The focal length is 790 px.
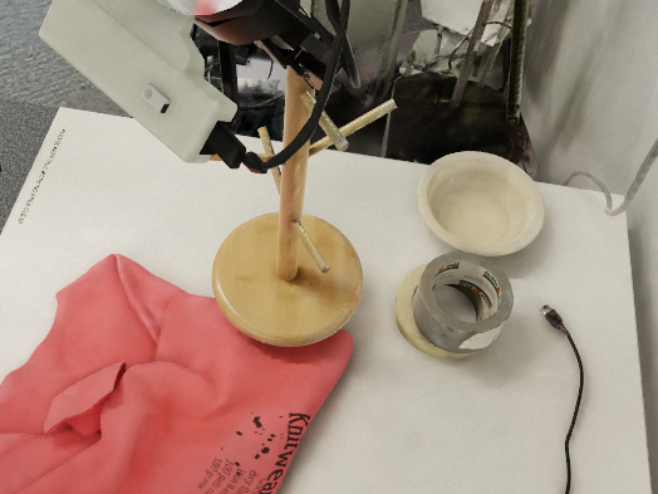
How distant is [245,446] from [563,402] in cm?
35.3

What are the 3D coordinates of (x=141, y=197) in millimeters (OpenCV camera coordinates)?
(-235, -61, 980)

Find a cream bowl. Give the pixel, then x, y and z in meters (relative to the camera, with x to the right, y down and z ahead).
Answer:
(499, 223), at (0.216, -0.030, 1.000)

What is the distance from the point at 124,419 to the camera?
77.7 centimetres

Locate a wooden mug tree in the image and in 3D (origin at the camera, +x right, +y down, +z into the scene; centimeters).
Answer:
(284, 302), at (-4.8, 5.9, 83.8)

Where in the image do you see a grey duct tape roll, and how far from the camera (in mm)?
[456,341], 845 mm

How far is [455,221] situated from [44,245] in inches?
19.81

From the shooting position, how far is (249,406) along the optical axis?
802mm

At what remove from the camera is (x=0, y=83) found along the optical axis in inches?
80.66

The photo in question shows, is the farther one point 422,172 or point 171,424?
point 422,172

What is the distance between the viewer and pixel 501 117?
151.3cm

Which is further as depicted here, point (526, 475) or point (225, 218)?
point (225, 218)

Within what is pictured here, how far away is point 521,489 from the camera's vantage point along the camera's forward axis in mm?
815

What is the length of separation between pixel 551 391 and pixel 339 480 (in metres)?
0.259

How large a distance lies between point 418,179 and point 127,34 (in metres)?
0.654

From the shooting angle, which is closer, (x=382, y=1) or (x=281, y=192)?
(x=281, y=192)

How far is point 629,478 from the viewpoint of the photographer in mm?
831

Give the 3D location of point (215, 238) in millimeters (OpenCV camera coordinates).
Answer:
(-138, -11, 955)

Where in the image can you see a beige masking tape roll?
[411, 334]

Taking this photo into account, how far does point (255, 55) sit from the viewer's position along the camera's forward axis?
5.281 ft

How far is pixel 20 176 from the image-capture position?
1888 millimetres
